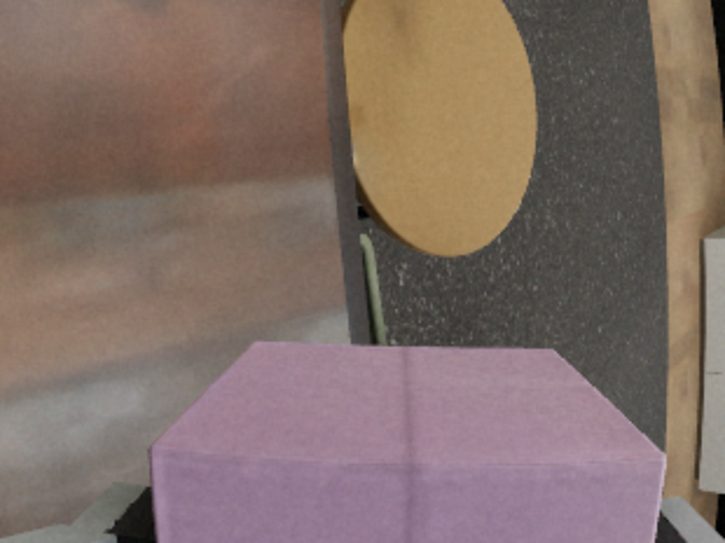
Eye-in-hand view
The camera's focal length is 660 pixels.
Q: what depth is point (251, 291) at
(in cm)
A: It's 23.1 cm away.
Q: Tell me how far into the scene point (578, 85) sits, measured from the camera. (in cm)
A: 174.2 cm from the camera.
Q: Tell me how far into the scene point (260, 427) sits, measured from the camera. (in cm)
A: The depth is 6.7 cm.
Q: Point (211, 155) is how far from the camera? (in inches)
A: Around 8.5 in.
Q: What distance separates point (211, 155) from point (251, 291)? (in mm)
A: Estimated: 49 mm.
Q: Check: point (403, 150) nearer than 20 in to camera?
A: No.
